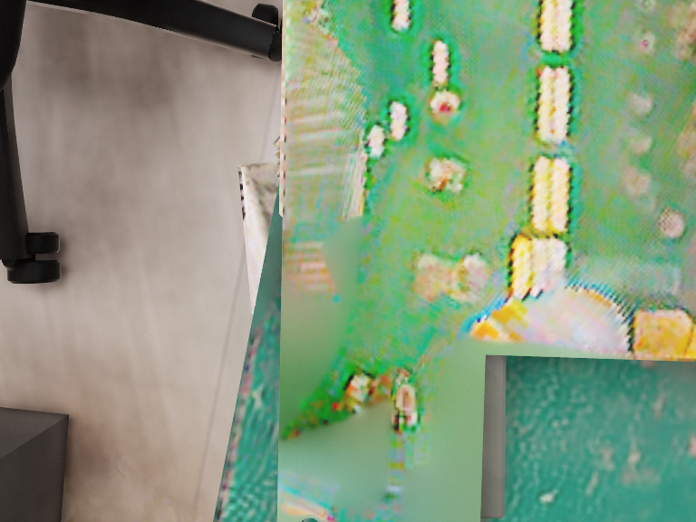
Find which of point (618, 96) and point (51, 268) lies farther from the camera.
Point (51, 268) is the more distant one.

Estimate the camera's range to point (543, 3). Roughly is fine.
I'd estimate 13 centimeters.

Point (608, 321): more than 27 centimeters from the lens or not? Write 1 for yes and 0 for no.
0

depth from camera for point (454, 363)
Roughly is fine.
It's 13 centimeters away.

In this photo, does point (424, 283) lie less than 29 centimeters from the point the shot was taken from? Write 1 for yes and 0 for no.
1

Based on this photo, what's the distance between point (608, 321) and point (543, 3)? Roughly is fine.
That's roughly 4 centimeters.

